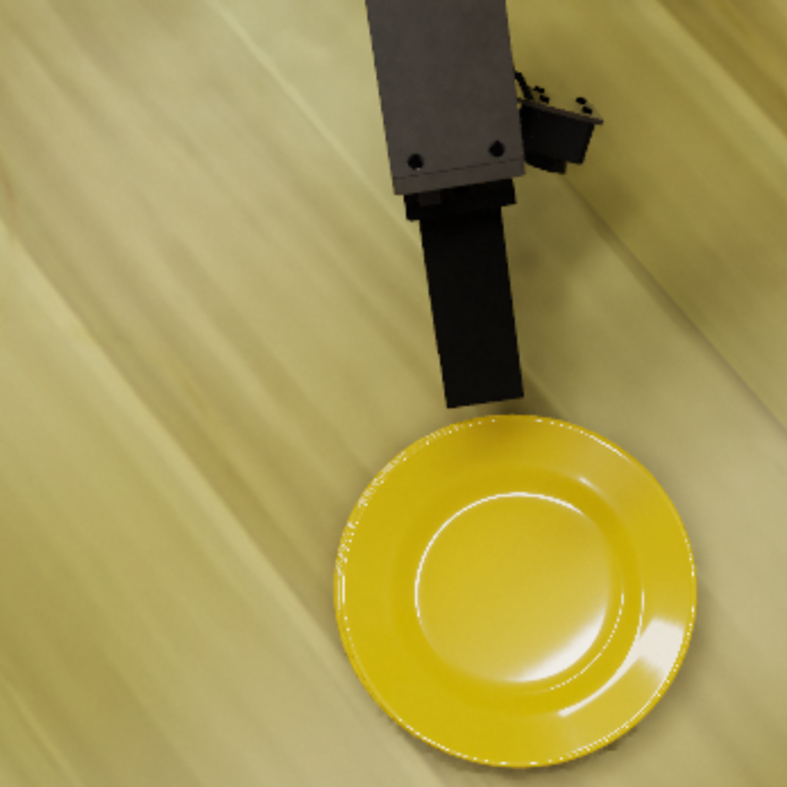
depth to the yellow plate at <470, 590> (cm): 74.5
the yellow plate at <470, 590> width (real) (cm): 14.5
